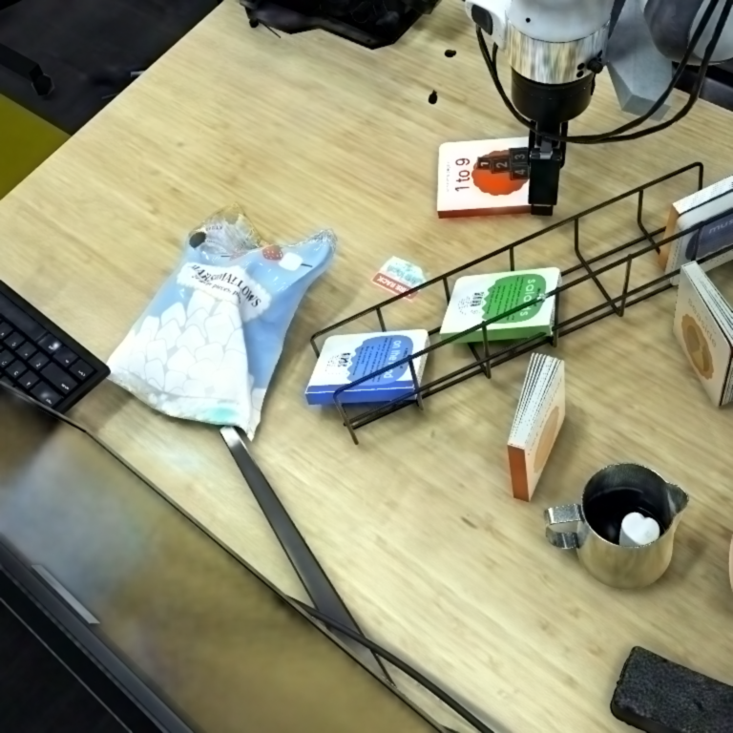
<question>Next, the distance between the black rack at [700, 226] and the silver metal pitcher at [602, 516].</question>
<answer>roughly 0.253 m</answer>
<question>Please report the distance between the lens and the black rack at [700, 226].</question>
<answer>It's roughly 0.855 m from the lens.</answer>
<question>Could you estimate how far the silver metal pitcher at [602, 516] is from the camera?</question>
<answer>Estimated at 0.854 m.</answer>
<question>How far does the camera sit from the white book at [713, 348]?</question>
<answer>The white book at [713, 348] sits about 0.841 m away.</answer>
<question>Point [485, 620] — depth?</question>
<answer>Roughly 0.828 m.</answer>
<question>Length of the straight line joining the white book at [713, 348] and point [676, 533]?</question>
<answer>Somewhere around 0.153 m.</answer>
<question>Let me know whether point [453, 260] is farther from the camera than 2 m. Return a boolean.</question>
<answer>false</answer>
